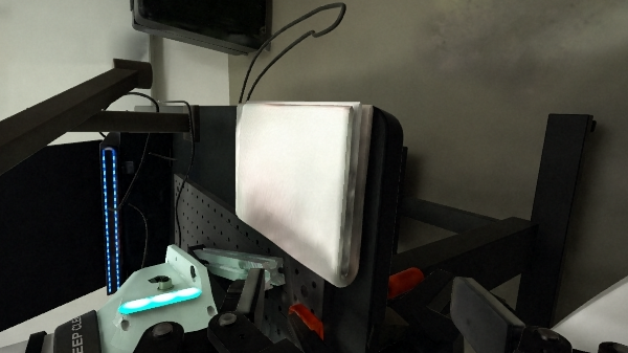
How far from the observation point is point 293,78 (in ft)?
5.222

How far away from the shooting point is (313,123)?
235 mm

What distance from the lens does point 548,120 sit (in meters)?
0.716

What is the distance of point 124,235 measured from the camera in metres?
0.670

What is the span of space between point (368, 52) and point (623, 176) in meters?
0.798

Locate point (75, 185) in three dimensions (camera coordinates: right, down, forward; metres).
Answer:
(-0.455, 0.018, 0.594)

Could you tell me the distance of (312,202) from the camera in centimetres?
24.5

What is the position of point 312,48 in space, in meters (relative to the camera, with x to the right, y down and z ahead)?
(-0.010, -0.580, 1.459)

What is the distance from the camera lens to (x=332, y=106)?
220 millimetres

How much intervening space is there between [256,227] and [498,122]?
2.616 feet

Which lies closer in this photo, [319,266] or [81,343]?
[319,266]

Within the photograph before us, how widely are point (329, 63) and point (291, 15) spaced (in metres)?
0.401

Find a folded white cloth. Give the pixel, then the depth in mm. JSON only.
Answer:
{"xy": [309, 190], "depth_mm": 246}

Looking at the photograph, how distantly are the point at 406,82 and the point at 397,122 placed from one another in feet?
3.045

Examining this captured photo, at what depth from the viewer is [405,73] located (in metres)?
1.088

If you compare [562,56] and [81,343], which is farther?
[562,56]

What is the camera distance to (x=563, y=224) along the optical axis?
71.3 cm

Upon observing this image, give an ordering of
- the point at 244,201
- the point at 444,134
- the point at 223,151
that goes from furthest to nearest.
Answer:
1. the point at 444,134
2. the point at 223,151
3. the point at 244,201
